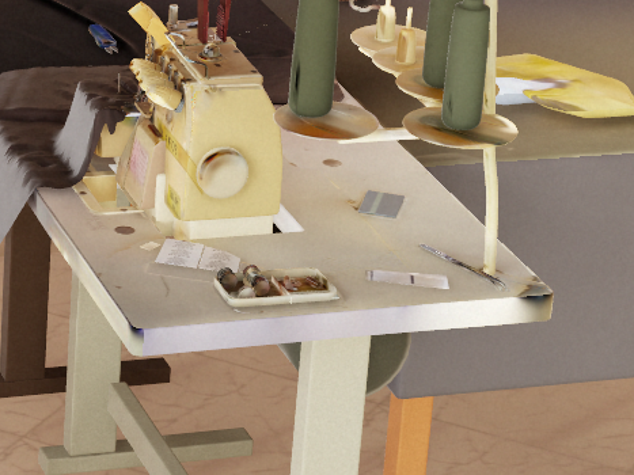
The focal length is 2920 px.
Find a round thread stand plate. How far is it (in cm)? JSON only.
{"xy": [345, 120], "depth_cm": 354.8}
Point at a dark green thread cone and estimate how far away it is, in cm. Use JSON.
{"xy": [473, 75], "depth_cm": 353.2}
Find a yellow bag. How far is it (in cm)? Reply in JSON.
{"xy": [561, 95], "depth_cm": 427.8}
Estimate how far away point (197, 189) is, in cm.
370.0
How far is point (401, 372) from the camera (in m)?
4.22
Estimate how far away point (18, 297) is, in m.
4.97
